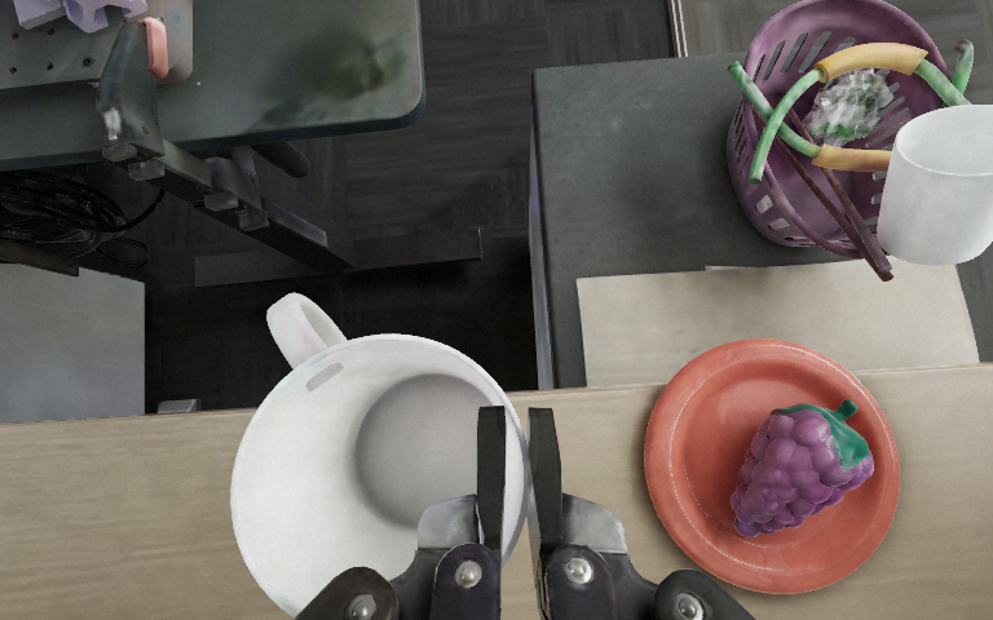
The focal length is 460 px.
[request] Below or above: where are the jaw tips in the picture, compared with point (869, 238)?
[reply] The jaw tips appear below point (869, 238) in the picture.
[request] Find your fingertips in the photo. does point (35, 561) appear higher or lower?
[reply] Point (35, 561) is lower in the photo.
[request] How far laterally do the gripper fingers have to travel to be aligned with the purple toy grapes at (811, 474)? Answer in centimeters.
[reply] 14.4 centimeters right or so.
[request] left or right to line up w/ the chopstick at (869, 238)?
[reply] My answer: right.
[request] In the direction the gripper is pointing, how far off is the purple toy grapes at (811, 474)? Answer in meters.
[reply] Roughly 0.048 meters.
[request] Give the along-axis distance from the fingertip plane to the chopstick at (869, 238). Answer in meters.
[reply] About 0.228 meters along the axis.
